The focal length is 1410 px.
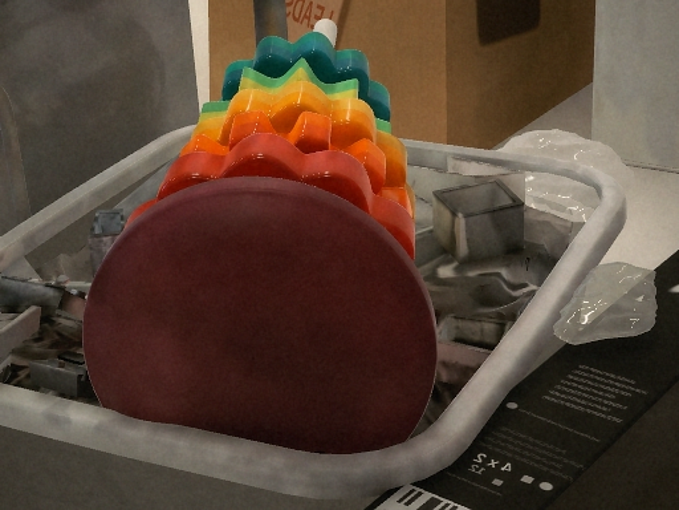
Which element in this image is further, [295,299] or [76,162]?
[76,162]

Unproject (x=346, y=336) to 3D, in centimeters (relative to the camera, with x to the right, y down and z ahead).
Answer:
(0.3, 3.4, 58.5)

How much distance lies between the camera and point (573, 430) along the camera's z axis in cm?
61.7

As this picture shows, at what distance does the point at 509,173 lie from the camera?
81.3cm

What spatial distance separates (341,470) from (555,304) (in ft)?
0.559

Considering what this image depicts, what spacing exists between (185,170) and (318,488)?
0.151 metres

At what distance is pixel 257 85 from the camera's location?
73.1 cm

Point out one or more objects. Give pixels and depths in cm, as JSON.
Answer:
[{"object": "crumpled plastic bag", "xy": [588, 318], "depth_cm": 66.4}, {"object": "stacking toy", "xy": [293, 275], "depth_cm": 57.6}, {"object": "grey hollow bracket", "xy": [474, 219], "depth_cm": 76.3}]

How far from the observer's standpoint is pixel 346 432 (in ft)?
1.989

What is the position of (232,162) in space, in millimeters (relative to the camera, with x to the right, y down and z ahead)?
(-46, -40, 615)

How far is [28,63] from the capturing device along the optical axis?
867mm

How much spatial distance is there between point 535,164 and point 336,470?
0.335m

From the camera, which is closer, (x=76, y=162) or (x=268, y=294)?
(x=268, y=294)

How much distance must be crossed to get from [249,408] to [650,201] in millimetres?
956

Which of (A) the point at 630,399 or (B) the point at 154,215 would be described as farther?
(A) the point at 630,399

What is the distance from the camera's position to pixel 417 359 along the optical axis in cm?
59.8

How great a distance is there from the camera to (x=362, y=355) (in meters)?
0.589

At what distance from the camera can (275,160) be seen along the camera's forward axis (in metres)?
0.611
